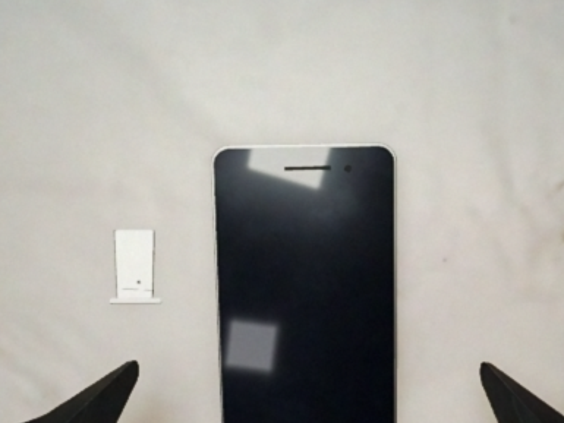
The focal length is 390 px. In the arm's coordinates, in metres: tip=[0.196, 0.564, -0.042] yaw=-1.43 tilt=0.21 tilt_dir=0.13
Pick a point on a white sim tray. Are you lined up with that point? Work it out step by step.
White sim tray: at (134, 271)
Going straight down, the gripper lands at: (313, 311)
Offset right in the picture ≈ -0.079 m
Offset up in the picture ≈ 0.016 m
Picture right, in the arm's axes = (cos(yaw), sin(yaw)) = (cos(-1.43), sin(-1.43)) = (0.140, -0.990)
Picture up, in the arm's axes = (-sin(yaw), cos(yaw)) = (0.990, 0.140)
Move = offset right · picture right + offset up · picture up = -0.079 · (0.140, -0.990) + 0.016 · (0.990, 0.140) = (0.005, 0.080) m
Goal = tip + move = (0.196, 0.564) + (0.005, 0.080) = (0.201, 0.644) m
Length of the move = √(0.005² + 0.080²) = 0.080 m
Lined up (within 0.02 m)? 0.080 ≥ 0.02, so no
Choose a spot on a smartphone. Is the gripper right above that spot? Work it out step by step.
Smartphone: at (283, 334)
Going straight down, the gripper lands at: (313, 311)
Offset right in the picture ≈ -0.012 m
Offset up in the picture ≈ -0.009 m
Picture right, in the arm's axes = (cos(yaw), sin(yaw)) = (cos(-1.43), sin(-1.43)) = (0.140, -0.990)
Picture up, in the arm's axes = (-sin(yaw), cos(yaw)) = (0.990, 0.140)
Move = offset right · picture right + offset up · picture up = -0.012 · (0.140, -0.990) + (-0.009) · (0.990, 0.140) = (-0.011, 0.011) m
Goal = tip + move = (0.196, 0.564) + (-0.011, 0.011) = (0.185, 0.575) m
Length of the move = √((-0.011)² + 0.011²) = 0.016 m
Lined up (within 0.02 m)? 0.016 < 0.02, so yes
